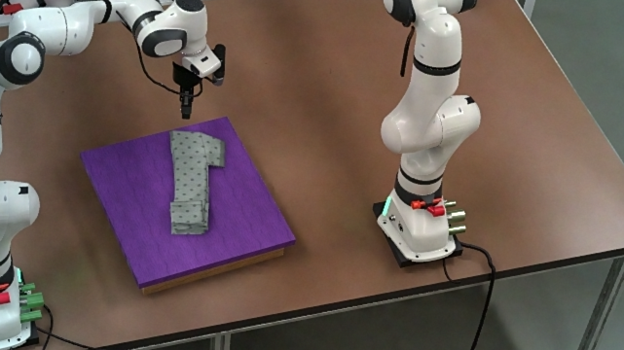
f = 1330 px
Operator: How distant is pixel (x=148, y=109) from the board at (x=250, y=231)? [m] Reply in plain English.
Robot: 0.58 meters
Operator: How far into the scene is the board at (x=250, y=231), counting from the camera? [m] Reply in plain English.
Robot: I'd estimate 3.33 meters.
Operator: When you look at this photo, can you tell me which of the two, pixel (x=616, y=268) or pixel (x=417, y=75), is positioned farther away from the camera that took it? Reply in plain English.
Robot: Pixel (x=616, y=268) sits farther back.
Operator: At what distance from the camera does pixel (x=301, y=223) appear? [m] Reply in plain English.
Robot: Roughly 3.46 meters.
